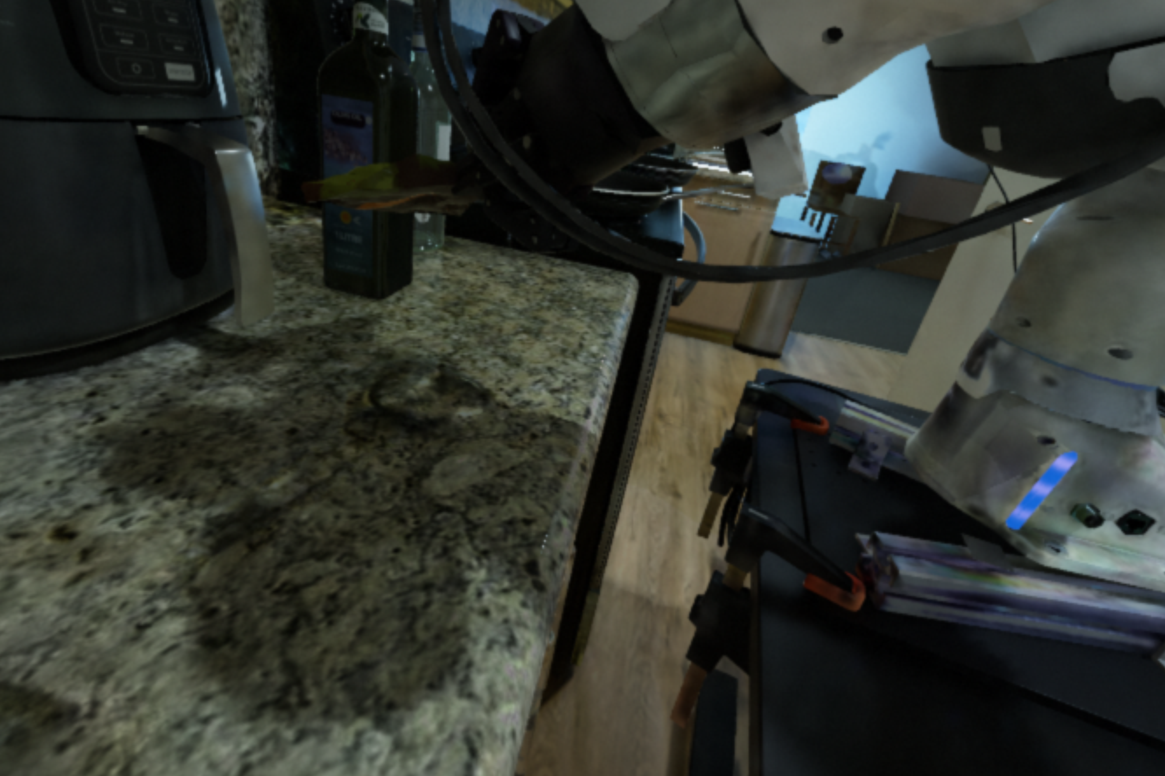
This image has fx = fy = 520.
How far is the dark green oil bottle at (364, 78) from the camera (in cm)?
46.2
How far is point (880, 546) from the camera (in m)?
0.406
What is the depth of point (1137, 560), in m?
0.392
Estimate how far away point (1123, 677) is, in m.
0.376
